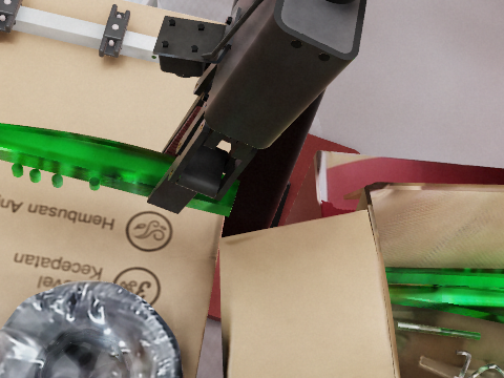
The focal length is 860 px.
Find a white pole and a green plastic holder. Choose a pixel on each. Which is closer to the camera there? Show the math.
White pole: at (19, 20), depth ≈ 72.6 cm
Green plastic holder: at (67, 148), depth ≈ 57.5 cm
Depths: 57.5 < 72.6
Answer: green plastic holder
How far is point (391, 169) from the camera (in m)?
0.82
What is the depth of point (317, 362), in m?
0.58
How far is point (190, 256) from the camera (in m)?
0.68
